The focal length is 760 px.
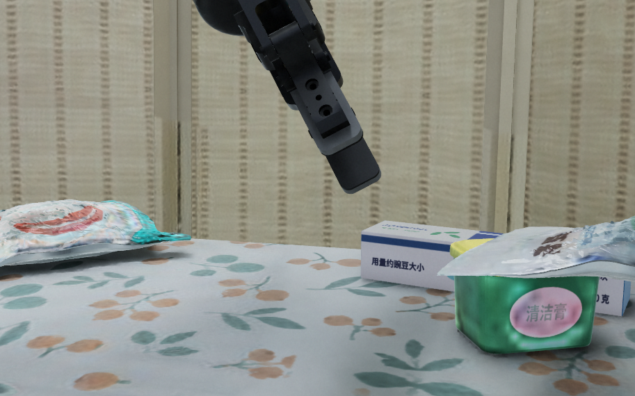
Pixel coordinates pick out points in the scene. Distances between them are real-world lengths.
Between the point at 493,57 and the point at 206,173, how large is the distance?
507 mm

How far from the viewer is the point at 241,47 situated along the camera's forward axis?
1218 mm

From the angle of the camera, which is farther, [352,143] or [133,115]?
[133,115]

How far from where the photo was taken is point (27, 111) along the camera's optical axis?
121.7cm

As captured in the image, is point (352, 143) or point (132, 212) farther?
point (132, 212)

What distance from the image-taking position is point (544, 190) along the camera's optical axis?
1.083 meters

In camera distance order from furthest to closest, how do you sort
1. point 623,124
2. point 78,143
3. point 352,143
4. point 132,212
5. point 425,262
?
point 78,143
point 623,124
point 132,212
point 425,262
point 352,143

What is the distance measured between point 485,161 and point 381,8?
0.278 m

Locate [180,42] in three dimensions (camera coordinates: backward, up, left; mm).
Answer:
(-1252, 258, 226)

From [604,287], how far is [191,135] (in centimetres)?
84.7

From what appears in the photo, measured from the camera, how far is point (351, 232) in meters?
1.200

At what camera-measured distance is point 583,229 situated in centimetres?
36.1

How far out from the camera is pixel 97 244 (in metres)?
0.692

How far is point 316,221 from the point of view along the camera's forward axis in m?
1.218

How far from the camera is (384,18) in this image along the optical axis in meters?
1.130

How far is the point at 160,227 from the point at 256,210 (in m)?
0.176

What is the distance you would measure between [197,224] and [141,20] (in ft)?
1.147

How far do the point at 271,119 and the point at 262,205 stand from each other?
0.468 ft

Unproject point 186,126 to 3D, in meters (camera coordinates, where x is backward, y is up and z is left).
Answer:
(-1.271, 0.120, 0.219)

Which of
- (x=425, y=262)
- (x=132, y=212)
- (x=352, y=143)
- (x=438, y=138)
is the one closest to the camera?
(x=352, y=143)

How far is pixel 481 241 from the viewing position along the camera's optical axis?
0.525 metres

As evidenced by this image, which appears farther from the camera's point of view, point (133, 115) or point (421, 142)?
point (133, 115)

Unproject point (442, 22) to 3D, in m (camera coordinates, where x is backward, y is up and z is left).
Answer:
(-1.101, 0.259, -0.184)
